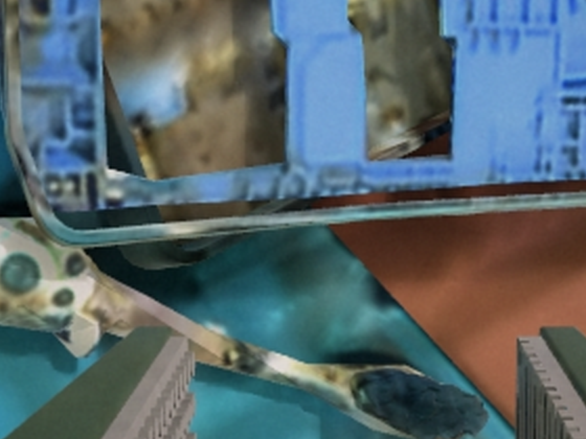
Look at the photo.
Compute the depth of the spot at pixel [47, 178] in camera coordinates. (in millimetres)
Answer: approx. 208 millimetres
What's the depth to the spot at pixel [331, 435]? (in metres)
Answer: approx. 0.251 metres
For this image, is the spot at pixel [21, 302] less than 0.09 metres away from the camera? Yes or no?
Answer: no
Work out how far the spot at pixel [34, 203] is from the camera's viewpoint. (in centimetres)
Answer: approx. 20.3 centimetres
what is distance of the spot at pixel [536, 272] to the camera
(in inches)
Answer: approx. 10.4 inches
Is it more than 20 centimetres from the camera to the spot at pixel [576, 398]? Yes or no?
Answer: no
